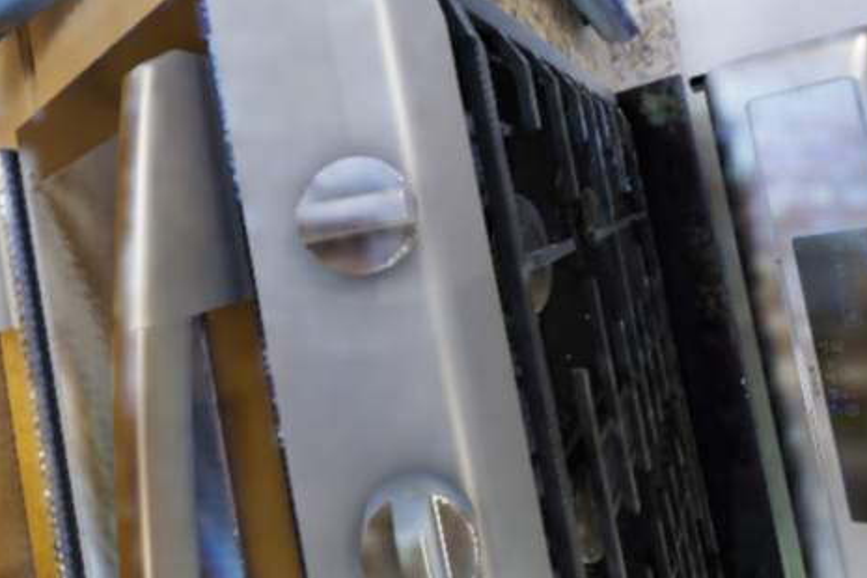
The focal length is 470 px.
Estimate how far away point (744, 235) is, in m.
0.556
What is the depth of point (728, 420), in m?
0.603
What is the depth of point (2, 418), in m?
0.415
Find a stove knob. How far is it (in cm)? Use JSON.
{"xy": [347, 207], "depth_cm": 15.9}
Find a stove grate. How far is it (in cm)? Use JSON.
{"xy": [463, 8], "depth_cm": 26.2}
